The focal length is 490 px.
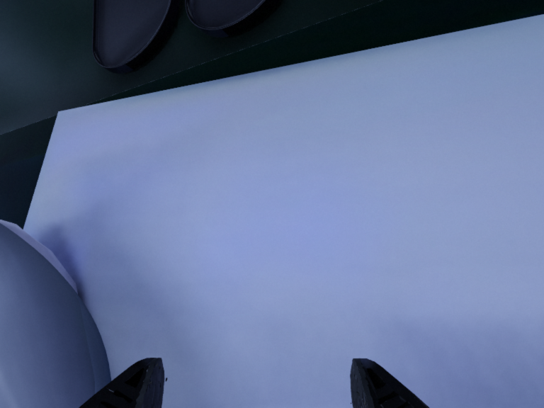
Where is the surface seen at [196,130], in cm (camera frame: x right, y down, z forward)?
(-4.9, -4.7, 31.4)

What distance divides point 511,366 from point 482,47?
13.9cm

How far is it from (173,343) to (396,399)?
19.7 centimetres

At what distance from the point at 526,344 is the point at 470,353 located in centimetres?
2.0

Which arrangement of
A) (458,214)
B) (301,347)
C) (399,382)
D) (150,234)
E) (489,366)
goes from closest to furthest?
(399,382), (489,366), (458,214), (301,347), (150,234)

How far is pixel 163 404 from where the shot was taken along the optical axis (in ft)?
0.86

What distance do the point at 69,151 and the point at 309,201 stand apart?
0.762ft

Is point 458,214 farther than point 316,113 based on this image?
No

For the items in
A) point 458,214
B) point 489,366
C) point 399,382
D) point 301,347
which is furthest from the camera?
point 301,347

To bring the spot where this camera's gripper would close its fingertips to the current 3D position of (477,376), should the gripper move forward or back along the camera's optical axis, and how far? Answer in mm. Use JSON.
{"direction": "forward", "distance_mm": 74}

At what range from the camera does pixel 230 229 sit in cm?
27.3

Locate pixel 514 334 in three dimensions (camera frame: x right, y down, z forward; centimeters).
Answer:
(9.1, 4.9, 18.2)

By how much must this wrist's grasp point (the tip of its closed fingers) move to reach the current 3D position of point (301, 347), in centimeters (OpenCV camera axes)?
(1.7, 3.2, 11.7)

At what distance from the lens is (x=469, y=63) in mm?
225

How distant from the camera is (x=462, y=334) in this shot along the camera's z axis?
0.19 metres

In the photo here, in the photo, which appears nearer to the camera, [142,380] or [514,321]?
[142,380]

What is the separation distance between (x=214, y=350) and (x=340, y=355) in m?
0.07

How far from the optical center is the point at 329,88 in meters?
0.27

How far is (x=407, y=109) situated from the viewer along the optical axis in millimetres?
235

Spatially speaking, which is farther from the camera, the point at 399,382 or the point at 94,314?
the point at 94,314

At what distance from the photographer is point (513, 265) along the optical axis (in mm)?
190

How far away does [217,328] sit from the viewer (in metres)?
0.26

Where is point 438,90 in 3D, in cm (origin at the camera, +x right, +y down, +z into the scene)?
(7.8, -5.4, 23.0)

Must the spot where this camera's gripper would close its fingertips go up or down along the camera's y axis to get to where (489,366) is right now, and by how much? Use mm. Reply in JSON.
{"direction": "down", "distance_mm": 26}

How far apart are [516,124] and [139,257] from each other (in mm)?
223

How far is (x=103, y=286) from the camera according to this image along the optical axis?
318 millimetres

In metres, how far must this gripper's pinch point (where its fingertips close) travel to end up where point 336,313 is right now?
0.12
